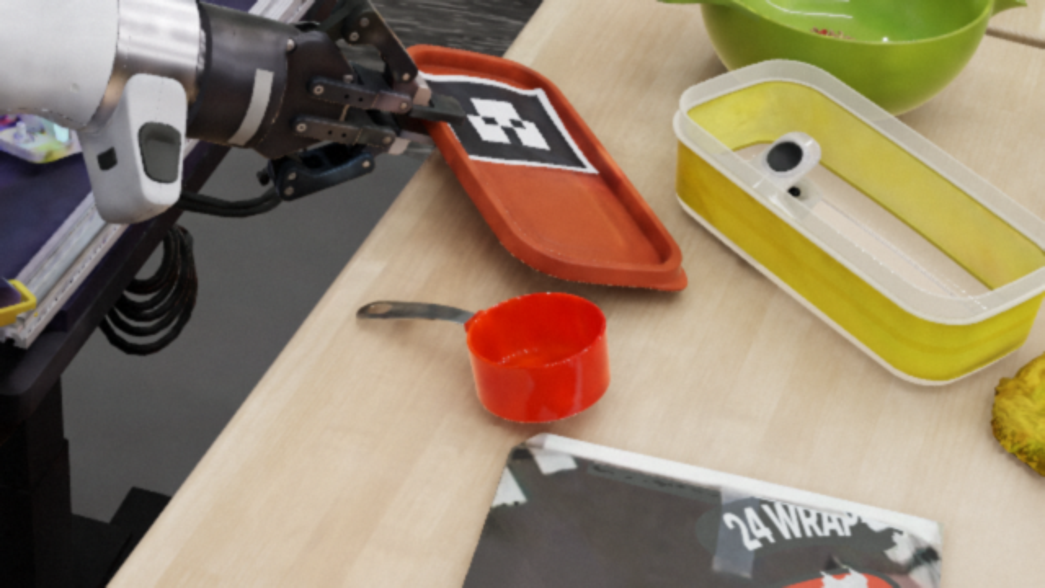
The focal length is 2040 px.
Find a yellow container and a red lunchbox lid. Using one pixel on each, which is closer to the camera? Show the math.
Yellow container: at (887, 268), depth: about 107.9 cm
Red lunchbox lid: at (538, 136), depth: about 124.4 cm
Comparison: 107.9 < 124.4
Answer: yellow container
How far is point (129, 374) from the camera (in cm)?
253.5
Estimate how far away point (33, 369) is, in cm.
135.7
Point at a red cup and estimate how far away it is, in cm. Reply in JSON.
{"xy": [567, 368], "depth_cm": 103.1}
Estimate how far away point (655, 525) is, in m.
1.005
